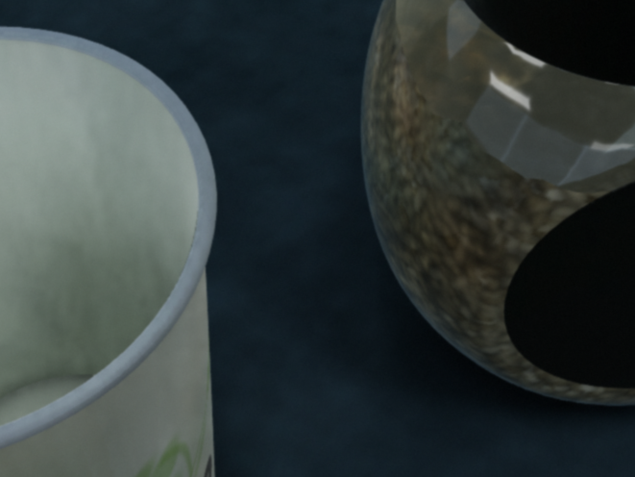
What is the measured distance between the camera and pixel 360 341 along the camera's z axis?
27.8cm

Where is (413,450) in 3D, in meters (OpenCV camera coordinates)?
(0.017, 0.038, 0.262)

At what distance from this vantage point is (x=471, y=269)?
0.729 feet

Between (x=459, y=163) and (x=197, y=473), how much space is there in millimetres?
62

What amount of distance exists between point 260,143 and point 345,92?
0.88 inches

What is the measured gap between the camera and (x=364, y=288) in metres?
0.285

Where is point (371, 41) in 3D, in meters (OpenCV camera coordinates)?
(0.009, -0.033, 0.247)

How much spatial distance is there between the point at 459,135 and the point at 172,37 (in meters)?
0.133

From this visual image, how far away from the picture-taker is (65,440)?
7.19 inches

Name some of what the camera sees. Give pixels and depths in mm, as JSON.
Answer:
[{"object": "white paper cup", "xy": [5, 177], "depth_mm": 235}]

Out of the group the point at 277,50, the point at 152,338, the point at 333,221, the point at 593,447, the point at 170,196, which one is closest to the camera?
the point at 152,338

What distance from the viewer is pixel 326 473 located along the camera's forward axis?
0.261 metres

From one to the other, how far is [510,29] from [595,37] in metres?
0.014

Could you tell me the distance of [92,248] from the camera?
245 millimetres

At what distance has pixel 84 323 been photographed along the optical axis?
0.854ft

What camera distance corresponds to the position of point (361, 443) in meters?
0.264

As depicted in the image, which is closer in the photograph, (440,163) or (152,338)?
(152,338)

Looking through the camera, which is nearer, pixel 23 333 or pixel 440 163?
pixel 440 163
